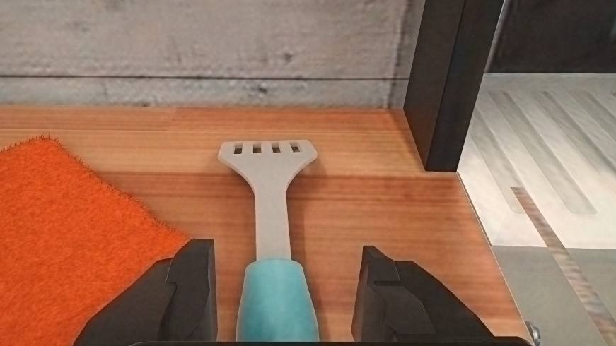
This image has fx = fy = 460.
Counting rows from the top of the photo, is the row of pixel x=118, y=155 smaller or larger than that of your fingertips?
smaller
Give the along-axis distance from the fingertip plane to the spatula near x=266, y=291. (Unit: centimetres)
0.6 centimetres
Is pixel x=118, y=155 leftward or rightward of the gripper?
left
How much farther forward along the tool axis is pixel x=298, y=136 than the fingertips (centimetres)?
9.5 centimetres
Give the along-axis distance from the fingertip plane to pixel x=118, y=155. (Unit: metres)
0.085 metres
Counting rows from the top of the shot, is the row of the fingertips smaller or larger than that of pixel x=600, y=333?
smaller
